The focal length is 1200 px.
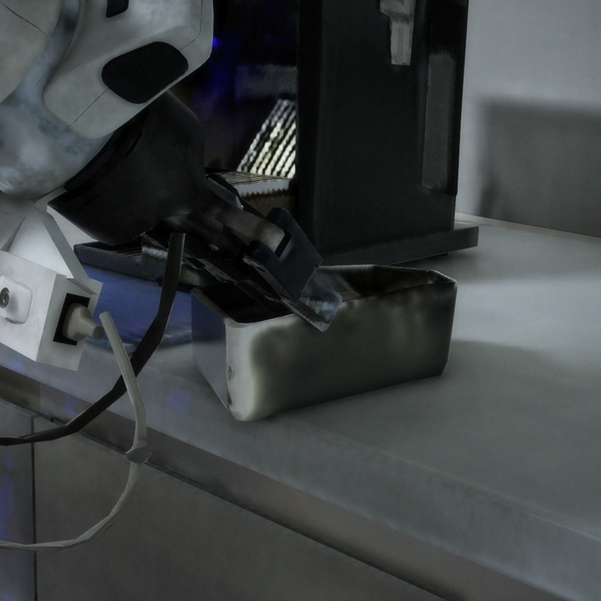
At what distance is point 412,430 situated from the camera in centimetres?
61.2

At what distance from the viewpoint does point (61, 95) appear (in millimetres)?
470

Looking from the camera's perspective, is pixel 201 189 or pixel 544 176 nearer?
pixel 201 189

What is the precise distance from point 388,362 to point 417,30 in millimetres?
368

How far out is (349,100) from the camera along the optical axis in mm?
902

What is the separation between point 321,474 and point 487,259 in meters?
0.473

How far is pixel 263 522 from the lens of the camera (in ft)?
2.133

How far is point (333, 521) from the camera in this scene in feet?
2.099

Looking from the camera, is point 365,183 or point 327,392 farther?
point 365,183

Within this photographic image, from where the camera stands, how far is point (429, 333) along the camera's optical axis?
2.257ft

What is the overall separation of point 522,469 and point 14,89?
0.286 m

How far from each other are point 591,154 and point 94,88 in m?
0.739

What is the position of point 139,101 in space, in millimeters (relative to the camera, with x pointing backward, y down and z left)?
(-481, -79, 64)

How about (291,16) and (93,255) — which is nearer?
(291,16)

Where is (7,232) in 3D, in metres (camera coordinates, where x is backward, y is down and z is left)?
(-0.499, -0.028, 0.122)

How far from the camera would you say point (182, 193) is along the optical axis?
52.9 centimetres

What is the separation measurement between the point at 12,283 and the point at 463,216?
0.814 meters

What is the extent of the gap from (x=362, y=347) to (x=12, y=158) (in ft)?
0.794

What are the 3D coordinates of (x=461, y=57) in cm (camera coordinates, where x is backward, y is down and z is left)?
(-99.0, -20.0, -13.3)

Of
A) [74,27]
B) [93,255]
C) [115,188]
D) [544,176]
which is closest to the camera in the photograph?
[74,27]

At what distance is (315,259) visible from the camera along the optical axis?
574mm

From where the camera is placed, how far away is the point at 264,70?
881mm

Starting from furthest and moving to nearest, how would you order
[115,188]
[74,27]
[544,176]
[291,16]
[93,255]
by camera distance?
1. [544,176]
2. [93,255]
3. [291,16]
4. [115,188]
5. [74,27]
